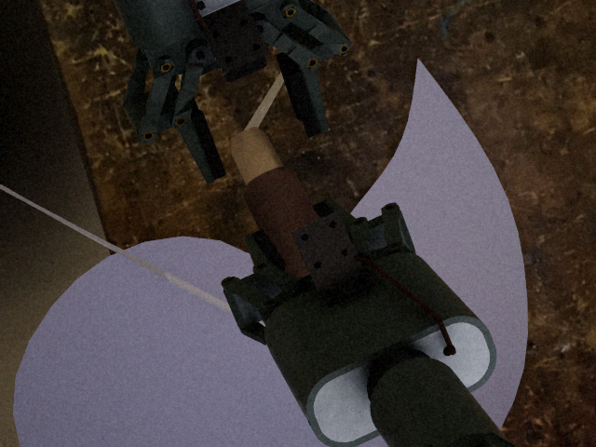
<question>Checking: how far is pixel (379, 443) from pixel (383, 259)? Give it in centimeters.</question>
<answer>25 cm.</answer>
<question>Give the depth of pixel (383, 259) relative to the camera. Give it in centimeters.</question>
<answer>106 cm.</answer>
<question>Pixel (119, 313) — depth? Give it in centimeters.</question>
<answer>130 cm.</answer>
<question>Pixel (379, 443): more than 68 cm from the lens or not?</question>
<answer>Yes.</answer>
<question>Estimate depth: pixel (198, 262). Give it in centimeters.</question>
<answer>130 cm.</answer>
